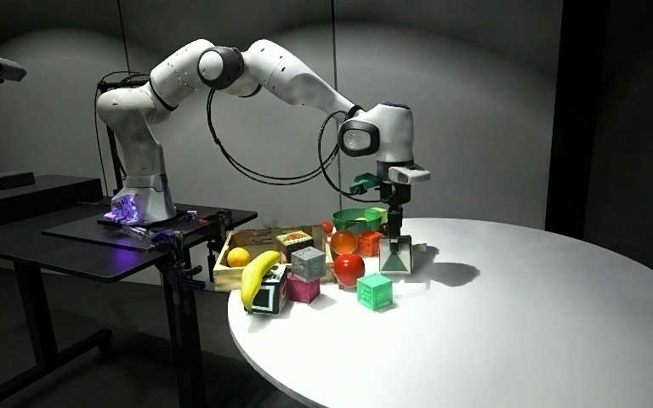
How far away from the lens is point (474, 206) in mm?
2058

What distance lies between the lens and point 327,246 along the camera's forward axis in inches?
43.72

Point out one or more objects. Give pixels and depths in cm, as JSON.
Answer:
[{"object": "green block", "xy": [369, 291], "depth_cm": 88.4}, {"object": "yellow banana", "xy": [252, 288], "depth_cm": 82.6}, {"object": "red toy fruit", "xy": [344, 269], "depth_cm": 96.0}, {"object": "grey block", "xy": [311, 258], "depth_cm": 89.2}, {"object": "orange ball", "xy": [343, 239], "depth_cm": 115.2}, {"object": "magenta block", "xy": [294, 289], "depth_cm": 93.1}]

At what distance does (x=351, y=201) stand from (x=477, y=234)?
991mm

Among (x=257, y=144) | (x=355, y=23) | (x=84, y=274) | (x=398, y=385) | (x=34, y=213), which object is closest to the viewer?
(x=398, y=385)

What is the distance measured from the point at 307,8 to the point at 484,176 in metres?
1.167

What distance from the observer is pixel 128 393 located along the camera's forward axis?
1.772 meters

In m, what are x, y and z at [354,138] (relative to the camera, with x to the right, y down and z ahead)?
(0.066, -0.151, 0.989)

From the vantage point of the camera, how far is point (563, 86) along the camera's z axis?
1827mm

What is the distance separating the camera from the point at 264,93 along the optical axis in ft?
7.310

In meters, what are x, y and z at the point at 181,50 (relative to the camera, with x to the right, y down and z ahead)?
(-0.385, -0.408, 1.130)

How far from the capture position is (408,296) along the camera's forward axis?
93.7 cm

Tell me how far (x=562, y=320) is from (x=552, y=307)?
0.053m

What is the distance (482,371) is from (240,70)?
84.4cm

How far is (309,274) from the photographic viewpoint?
35.58 inches

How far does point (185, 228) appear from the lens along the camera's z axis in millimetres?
1292

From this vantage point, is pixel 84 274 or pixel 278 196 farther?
pixel 278 196

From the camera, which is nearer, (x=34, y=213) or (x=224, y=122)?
(x=34, y=213)
